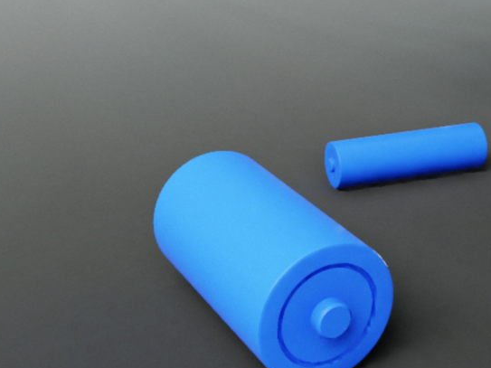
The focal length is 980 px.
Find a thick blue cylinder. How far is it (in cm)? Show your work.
Position in the image: (241, 210)
Endpoints: (219, 315), (322, 212)
Span in pixels = √((322 − 219)² + (315 − 212)²) = 146 px
True span ≈ 3.2 cm
Depth = focal length × true span / span in pixels = 980 × 3.2 / 146 = 21.5 cm
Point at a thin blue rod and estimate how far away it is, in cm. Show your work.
Position in the image: (348, 155)
Endpoints: (325, 166), (486, 142)
Span in pixels = √((486 − 325)² + (166 − 142)²) = 163 px
True span ≈ 5.2 cm
Depth = focal length × true span / span in pixels = 980 × 5.2 / 163 = 31.3 cm
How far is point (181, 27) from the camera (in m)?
0.473
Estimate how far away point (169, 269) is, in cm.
25.7
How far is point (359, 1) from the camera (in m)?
0.517
